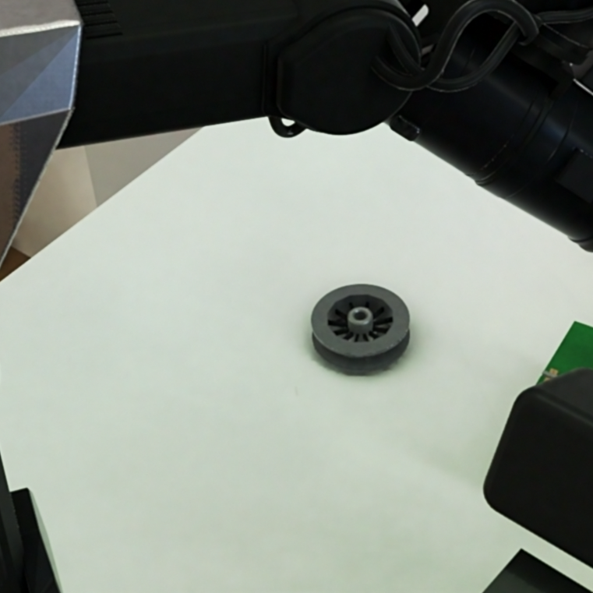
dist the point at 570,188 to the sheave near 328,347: 0.390 m
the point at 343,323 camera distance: 0.958 m
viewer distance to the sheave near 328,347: 0.935 m
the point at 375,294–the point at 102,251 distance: 0.220 m
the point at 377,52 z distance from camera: 0.504 m
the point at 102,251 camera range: 1.046 m
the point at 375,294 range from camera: 0.967 m
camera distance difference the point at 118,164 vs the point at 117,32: 1.161 m
